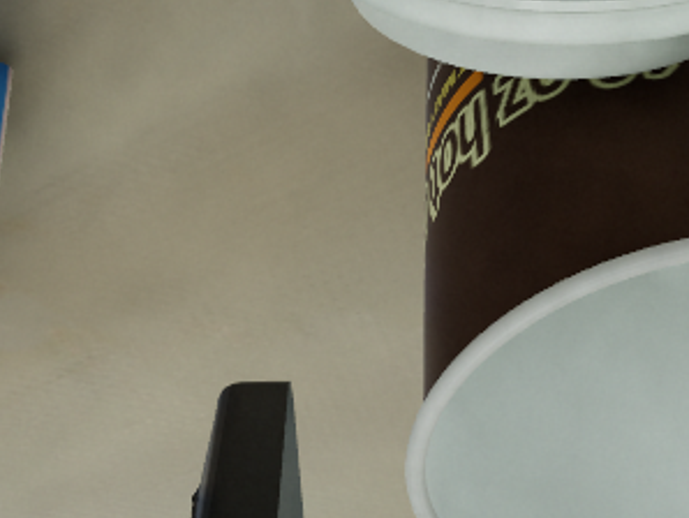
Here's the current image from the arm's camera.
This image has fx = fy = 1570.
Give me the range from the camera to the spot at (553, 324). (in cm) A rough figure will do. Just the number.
29

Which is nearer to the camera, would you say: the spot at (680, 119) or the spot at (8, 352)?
spot at (680, 119)

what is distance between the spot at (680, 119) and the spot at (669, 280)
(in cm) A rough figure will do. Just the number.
8

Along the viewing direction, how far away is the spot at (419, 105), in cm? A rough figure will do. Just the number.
32

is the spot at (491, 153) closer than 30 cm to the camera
Yes.

